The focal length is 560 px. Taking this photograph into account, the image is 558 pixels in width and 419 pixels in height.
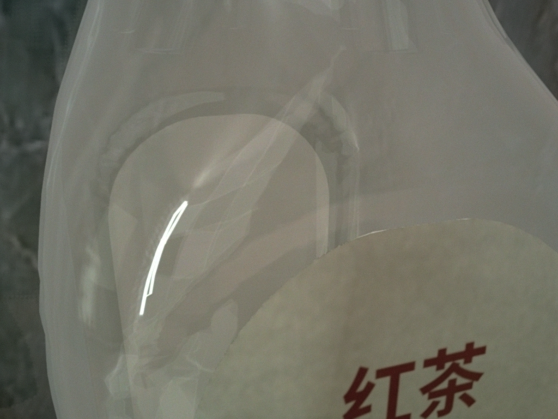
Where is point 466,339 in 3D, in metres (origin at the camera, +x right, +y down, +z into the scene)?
(0.016, 0.011, 0.048)

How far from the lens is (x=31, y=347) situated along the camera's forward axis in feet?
0.324

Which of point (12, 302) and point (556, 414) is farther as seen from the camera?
point (12, 302)

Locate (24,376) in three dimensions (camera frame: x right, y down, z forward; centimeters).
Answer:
(-4.6, 3.0, 10.0)

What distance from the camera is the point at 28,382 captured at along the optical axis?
0.331ft

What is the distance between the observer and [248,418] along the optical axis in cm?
4.3

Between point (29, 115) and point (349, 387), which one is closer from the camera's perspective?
point (349, 387)

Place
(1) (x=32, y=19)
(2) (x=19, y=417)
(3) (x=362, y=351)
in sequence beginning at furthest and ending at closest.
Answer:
(2) (x=19, y=417), (1) (x=32, y=19), (3) (x=362, y=351)

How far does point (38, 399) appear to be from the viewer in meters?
0.103

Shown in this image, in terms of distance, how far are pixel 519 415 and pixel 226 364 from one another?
0.031 meters

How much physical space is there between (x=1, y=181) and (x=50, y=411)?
1.78 inches

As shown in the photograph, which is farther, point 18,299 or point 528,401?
point 18,299

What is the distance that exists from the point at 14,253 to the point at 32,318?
1.2 cm

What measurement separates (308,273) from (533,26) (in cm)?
9.4

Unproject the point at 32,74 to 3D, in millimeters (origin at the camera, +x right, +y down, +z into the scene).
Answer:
(-37, -20, 84)

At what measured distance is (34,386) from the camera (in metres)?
0.102

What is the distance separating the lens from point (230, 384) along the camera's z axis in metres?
0.041

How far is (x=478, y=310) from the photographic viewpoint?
4.7cm

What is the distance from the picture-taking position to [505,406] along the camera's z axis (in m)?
0.053

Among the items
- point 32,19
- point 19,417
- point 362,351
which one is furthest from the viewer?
point 19,417

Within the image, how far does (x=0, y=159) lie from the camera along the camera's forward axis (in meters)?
0.087
